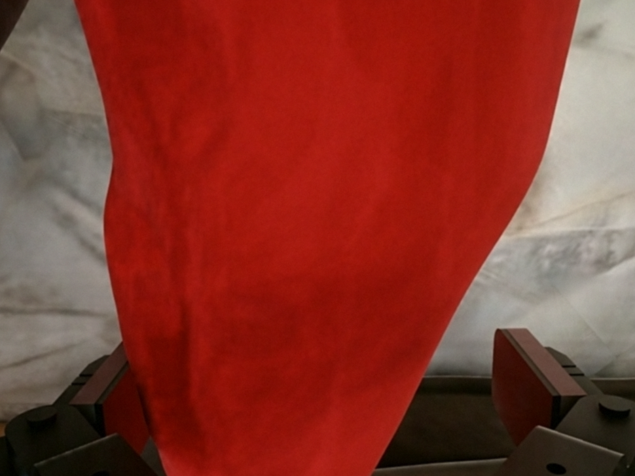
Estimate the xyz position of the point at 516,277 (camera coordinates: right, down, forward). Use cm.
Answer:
(29.4, 5.9, 83.8)

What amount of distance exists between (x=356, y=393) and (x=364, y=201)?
0.166ft

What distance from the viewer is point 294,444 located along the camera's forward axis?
0.129 meters

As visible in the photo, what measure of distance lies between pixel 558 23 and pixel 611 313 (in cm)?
90.3

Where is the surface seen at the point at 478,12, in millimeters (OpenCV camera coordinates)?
(29, -41, 104)

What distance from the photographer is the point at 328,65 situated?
9.1 cm

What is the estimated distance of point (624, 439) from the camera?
9.1 centimetres

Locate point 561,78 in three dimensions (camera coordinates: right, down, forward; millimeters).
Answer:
(64, -42, 150)

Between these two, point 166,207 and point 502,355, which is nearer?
point 166,207

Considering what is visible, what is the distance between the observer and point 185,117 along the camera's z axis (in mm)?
88

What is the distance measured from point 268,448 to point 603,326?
3.085 ft

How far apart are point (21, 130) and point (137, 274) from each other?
0.592 metres

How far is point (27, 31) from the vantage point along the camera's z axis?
0.556 meters

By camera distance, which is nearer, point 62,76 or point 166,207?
point 166,207

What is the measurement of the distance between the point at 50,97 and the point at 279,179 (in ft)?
1.912

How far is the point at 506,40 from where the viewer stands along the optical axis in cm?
11.3

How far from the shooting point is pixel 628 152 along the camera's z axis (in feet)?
2.434

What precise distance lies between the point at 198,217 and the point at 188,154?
0.010 m

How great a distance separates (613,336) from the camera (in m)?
0.947

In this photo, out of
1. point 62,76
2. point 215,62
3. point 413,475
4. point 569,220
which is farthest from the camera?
point 569,220

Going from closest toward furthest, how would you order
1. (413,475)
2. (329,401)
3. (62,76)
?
1. (329,401)
2. (62,76)
3. (413,475)

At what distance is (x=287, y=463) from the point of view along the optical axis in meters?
0.131

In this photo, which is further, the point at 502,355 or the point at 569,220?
the point at 569,220
